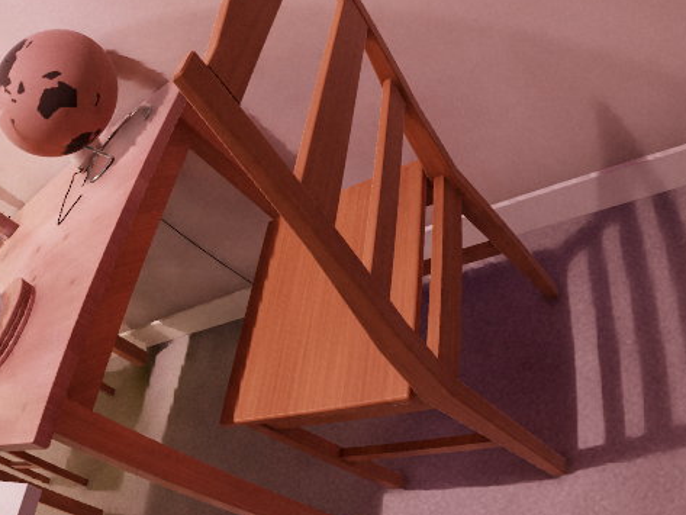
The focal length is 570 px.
Tell me which of the chair seen at (356,351) and the surface at (228,356) sits nearer to the lens.
[a] the surface at (228,356) [b] the chair seen at (356,351)
b
whats closer to the camera the surface at (199,319) or the surface at (125,32)
[a] the surface at (199,319) [b] the surface at (125,32)
b
In this photo, does the surface at (374,322) lie less than 100 cm from the point the shot was taken from?
[a] No [b] Yes
b
Find the depth of the surface at (139,248).
[a] 87.9 cm [b] 51.9 cm
a
